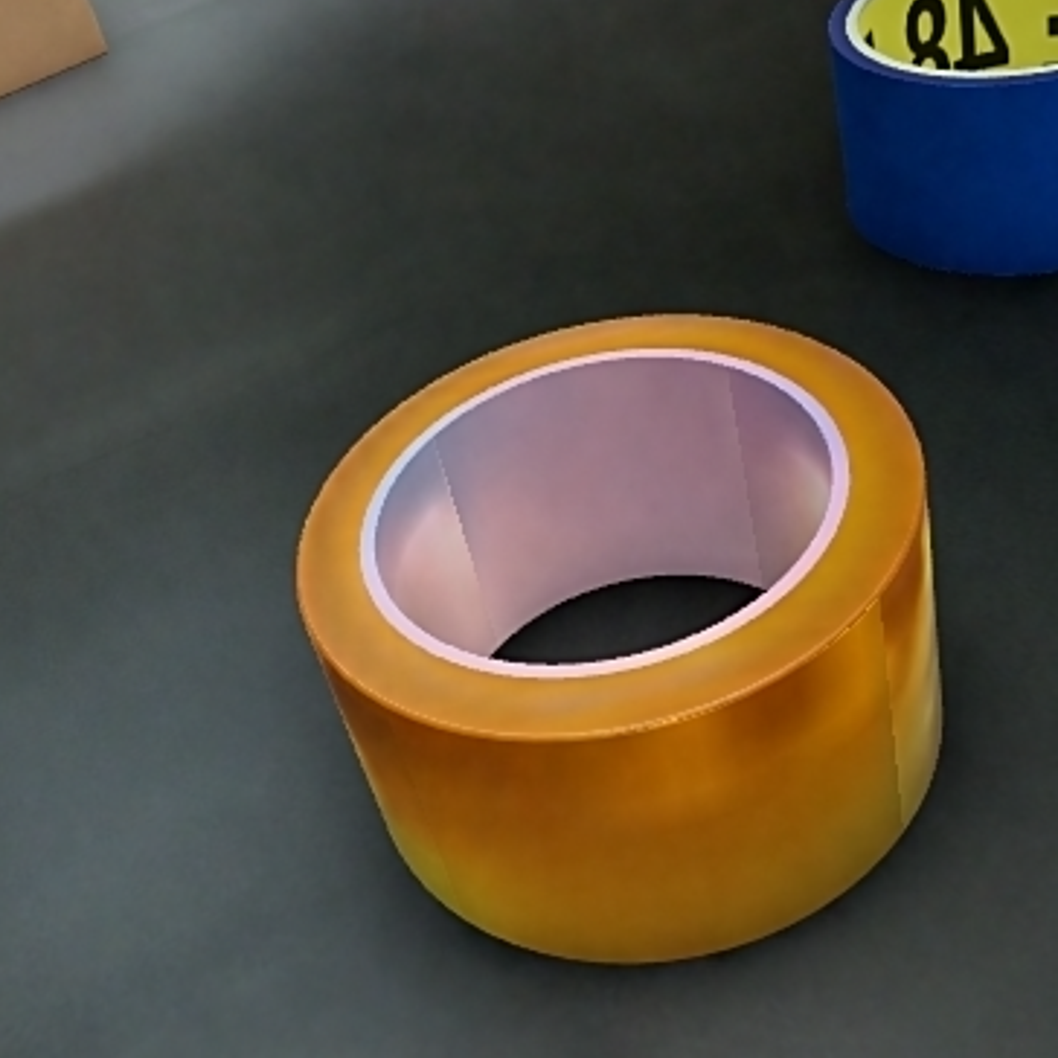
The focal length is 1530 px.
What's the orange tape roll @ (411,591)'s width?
Around 9.1 centimetres.
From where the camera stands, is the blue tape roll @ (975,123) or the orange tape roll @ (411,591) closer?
The orange tape roll.
